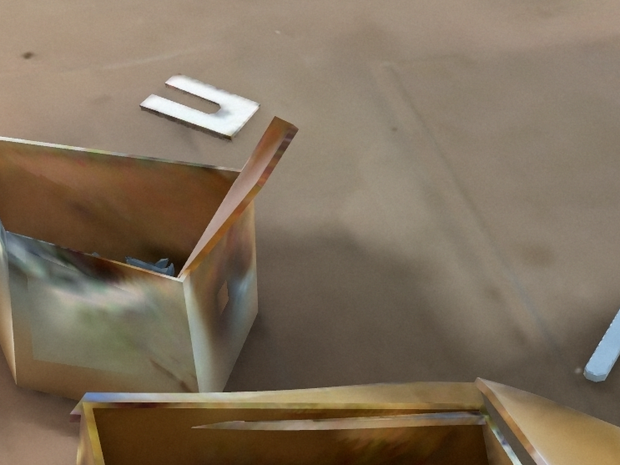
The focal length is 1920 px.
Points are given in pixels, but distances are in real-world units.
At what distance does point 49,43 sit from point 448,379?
322mm

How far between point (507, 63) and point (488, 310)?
0.681 feet

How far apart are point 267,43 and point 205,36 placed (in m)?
0.033

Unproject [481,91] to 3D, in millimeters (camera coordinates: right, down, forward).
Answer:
(88, -73, 989)

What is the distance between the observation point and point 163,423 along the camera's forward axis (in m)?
0.655

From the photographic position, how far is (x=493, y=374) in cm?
81.3

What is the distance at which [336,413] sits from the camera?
667 millimetres

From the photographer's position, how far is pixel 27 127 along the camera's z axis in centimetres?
94.6

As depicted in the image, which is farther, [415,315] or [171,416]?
[415,315]

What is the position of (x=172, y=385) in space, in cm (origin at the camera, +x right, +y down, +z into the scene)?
(-5.5, 6.1, 76.7)

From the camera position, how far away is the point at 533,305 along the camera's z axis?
0.851 metres

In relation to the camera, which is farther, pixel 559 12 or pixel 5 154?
pixel 559 12

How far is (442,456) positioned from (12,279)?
0.190 metres

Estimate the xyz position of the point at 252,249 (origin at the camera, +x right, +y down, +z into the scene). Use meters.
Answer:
(-0.024, 0.007, 0.811)

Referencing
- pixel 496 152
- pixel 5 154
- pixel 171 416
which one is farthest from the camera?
pixel 496 152

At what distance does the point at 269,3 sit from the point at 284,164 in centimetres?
15.2

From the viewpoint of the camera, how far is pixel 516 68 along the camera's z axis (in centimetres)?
100.8

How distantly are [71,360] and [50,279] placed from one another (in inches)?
1.63

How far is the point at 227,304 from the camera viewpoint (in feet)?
2.590

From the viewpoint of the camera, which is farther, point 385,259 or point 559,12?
point 559,12

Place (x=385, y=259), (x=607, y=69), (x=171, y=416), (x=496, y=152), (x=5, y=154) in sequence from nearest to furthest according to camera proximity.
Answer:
(x=171, y=416) → (x=5, y=154) → (x=385, y=259) → (x=496, y=152) → (x=607, y=69)

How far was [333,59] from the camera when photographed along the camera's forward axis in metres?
1.008

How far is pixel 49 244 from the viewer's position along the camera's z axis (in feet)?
2.430
